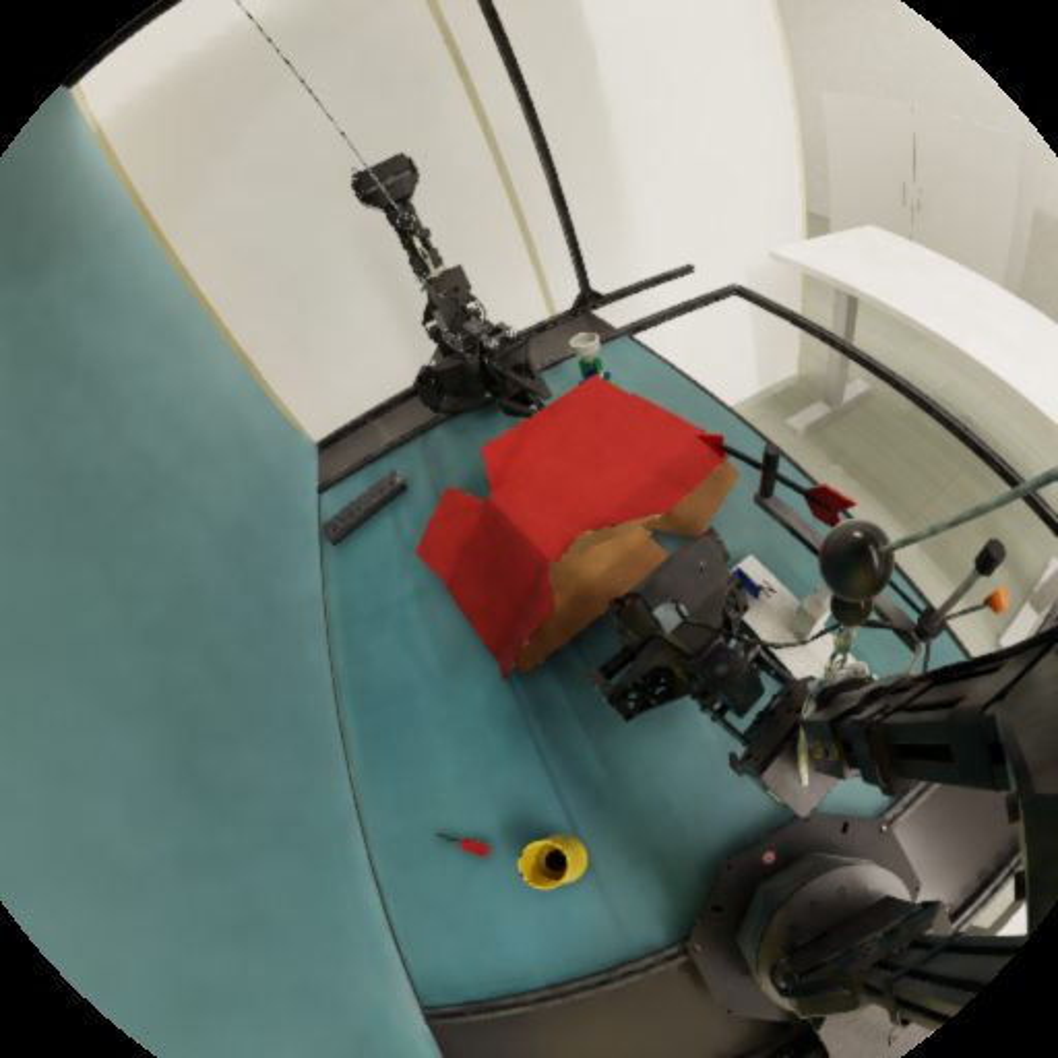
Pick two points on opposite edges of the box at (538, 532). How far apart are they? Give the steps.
Actual size ≈ 36.1 cm
Edges: (454, 600), (681, 418)
Size in pixels = sqrt((681 - 454)^2 + (600 - 418)^2) = 291 px
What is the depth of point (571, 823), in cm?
36.5
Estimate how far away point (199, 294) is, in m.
0.703
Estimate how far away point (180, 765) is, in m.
0.256
